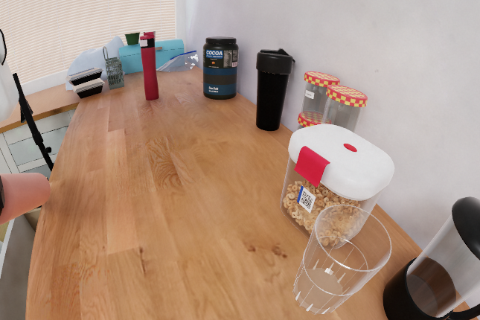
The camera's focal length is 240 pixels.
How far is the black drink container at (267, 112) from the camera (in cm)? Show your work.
Physical size ≈ 7.4 cm
Opposite edges: (256, 99), (284, 103)
Size in the image = √((284 - 256)² + (103 - 99)²) = 28 px
Distance from the camera = focal length · physical size / size in the image = 240 · 7.4 / 28 = 63.4 cm
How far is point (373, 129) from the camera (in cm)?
40.1
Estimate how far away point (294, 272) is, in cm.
31.8
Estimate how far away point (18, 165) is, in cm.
91.0
